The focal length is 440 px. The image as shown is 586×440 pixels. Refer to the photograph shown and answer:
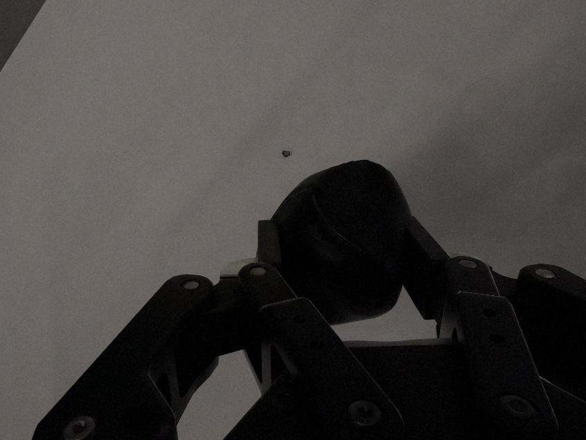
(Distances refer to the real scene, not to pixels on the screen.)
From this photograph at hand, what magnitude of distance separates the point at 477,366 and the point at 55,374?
1.011ft

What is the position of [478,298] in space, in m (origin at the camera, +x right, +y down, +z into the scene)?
(0.043, 0.018, 0.105)

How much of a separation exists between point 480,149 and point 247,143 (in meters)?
0.135

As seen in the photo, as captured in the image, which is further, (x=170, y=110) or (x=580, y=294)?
(x=170, y=110)

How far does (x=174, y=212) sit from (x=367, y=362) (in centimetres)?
19.1

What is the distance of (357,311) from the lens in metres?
0.152

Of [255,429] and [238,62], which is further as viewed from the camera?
[238,62]

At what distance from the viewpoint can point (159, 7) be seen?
217mm

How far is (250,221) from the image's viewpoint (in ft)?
0.874

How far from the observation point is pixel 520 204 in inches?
10.83

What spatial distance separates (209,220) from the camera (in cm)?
26.4

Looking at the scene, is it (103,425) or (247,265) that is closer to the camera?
(103,425)

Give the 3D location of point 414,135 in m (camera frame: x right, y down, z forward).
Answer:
(0.069, -0.048, 0.253)

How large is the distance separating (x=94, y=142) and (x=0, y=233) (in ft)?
0.284

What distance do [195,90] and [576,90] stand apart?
21.0 cm

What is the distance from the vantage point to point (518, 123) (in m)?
0.255

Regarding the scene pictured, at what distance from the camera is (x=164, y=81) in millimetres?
231

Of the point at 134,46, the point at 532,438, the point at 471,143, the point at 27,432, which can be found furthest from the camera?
the point at 27,432

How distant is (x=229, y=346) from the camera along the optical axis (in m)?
0.122

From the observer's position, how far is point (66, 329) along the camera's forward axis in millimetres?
287

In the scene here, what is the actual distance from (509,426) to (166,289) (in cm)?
8.1

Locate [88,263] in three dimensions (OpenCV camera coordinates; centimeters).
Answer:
(-13.0, 2.8, 27.0)

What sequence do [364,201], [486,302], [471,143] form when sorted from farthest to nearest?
[471,143] → [364,201] → [486,302]
